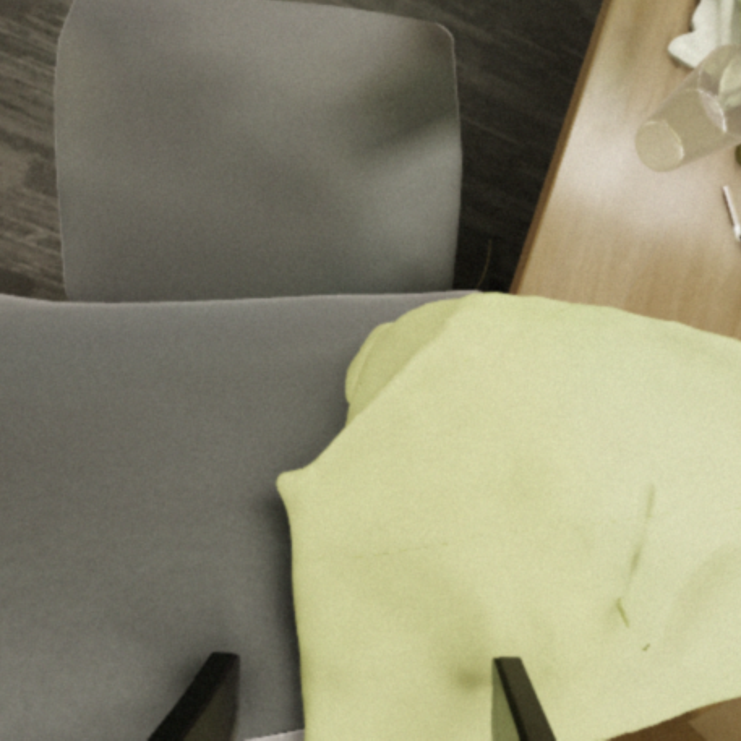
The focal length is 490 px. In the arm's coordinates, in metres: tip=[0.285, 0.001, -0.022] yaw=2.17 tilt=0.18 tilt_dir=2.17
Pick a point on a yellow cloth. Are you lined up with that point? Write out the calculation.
Yellow cloth: pixel (464, 493)
Going straight down, the gripper lands at: (362, 671)
Gap right in the image ≈ 0.030 m
Gap up in the image ≈ 0.045 m
Image right, in the arm's axes = (cos(yaw), sin(yaw)) = (cos(2.17), sin(2.17)) = (-0.564, 0.826)
Image up, in the arm's axes = (-sin(yaw), cos(yaw)) = (-0.826, -0.564)
Move = gap right × image right + gap up × image up = 0.030 × (-0.564, 0.826) + 0.045 × (-0.826, -0.564) = (-0.054, -0.001) m
Target = tip + move = (0.285, 0.001) + (-0.054, -0.001) = (0.231, 0.000) m
Length of the move = √((-0.054)² + (-0.001)²) = 0.054 m
Lined up (within 0.02 m)? 0.054 ≥ 0.02, so no
